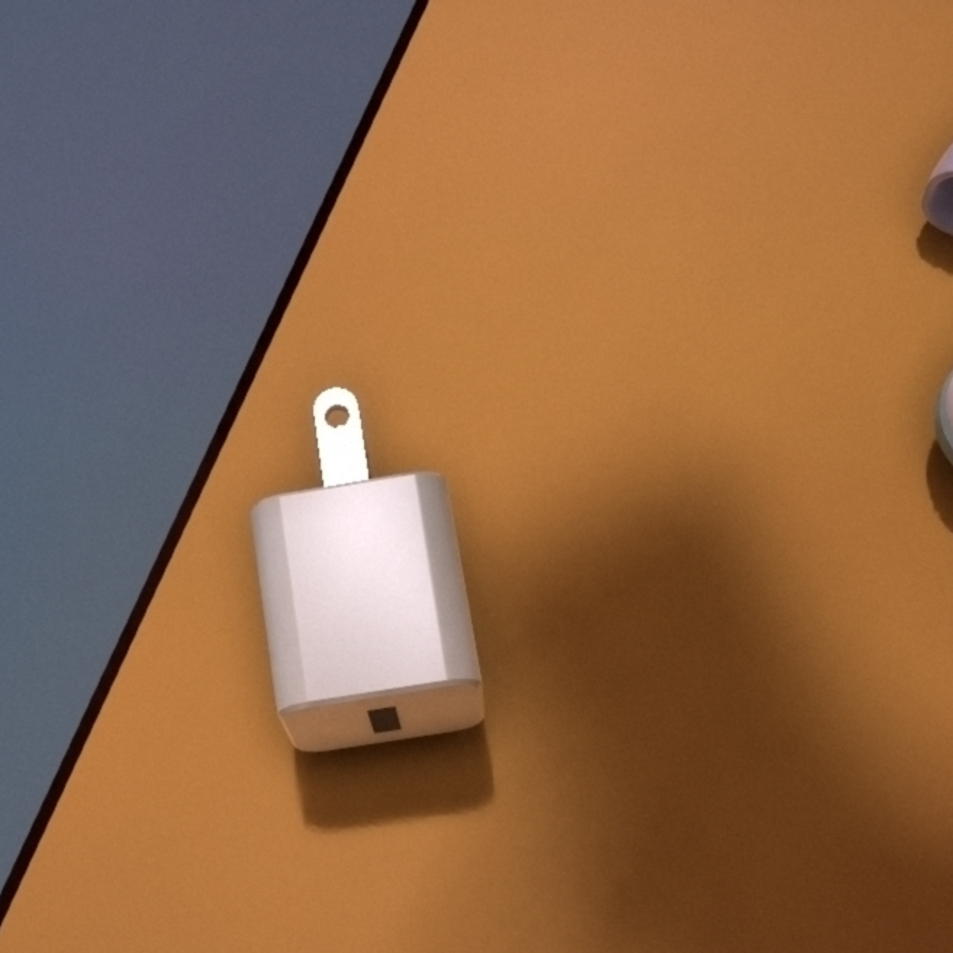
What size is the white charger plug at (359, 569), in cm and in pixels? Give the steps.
True span ≈ 4.7 cm
Edges: (331, 387), (386, 740)
Span in pixels = √((386 - 331)² + (740 - 387)²) = 357 px
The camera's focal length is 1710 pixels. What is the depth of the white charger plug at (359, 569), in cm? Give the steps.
Distance from the camera = focal length × true span / span in pixels = 1710 × 4.7 / 357 = 22.5 cm
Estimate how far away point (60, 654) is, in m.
0.243
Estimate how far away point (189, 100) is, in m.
0.270
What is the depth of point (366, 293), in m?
0.255
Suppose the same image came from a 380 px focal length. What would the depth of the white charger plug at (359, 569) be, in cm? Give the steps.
Distance from the camera = focal length × true span / span in pixels = 380 × 4.7 / 357 = 5.0 cm
